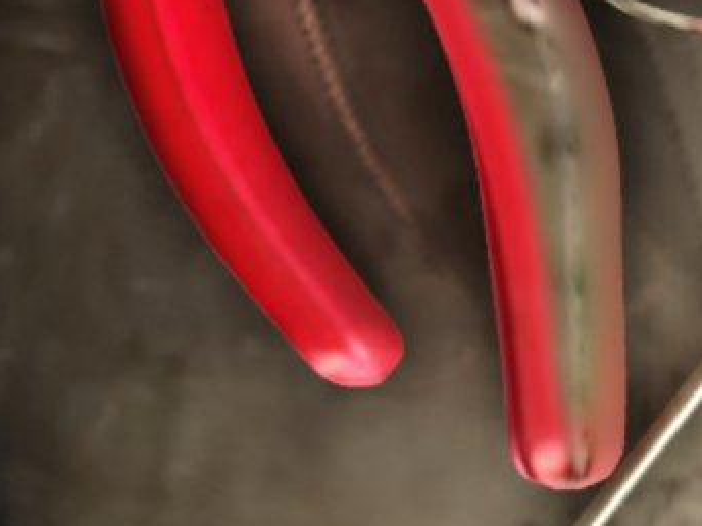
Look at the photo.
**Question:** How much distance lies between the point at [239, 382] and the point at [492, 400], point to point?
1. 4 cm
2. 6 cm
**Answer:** 1. 4 cm

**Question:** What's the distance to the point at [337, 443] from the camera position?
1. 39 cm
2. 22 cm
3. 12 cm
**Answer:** 1. 39 cm

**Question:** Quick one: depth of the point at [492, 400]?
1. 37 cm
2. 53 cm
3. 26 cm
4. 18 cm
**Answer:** 1. 37 cm

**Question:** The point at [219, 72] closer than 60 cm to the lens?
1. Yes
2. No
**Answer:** 1. Yes

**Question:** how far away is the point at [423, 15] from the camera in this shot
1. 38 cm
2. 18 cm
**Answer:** 1. 38 cm

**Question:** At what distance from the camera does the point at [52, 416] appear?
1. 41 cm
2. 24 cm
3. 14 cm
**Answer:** 1. 41 cm

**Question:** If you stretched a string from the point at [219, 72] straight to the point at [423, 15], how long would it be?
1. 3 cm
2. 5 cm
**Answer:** 1. 3 cm

